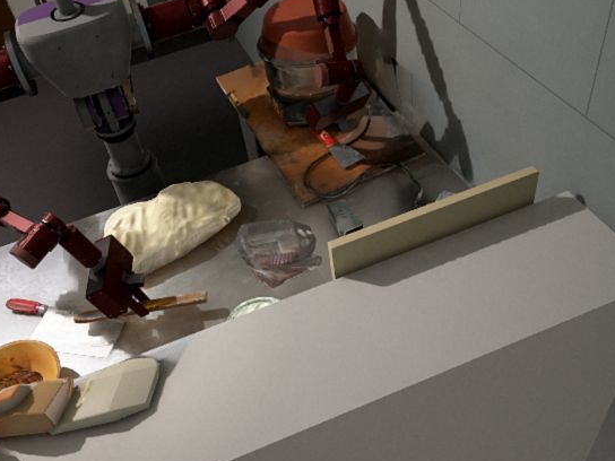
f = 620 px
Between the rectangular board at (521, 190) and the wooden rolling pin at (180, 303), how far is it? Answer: Roughly 0.75 m.
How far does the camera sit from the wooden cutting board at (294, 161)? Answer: The wooden cutting board at (294, 161) sits about 1.74 m away.
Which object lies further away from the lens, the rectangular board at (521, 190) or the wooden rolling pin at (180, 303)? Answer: The wooden rolling pin is deeper.
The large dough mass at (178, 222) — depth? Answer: The depth is 1.51 m.
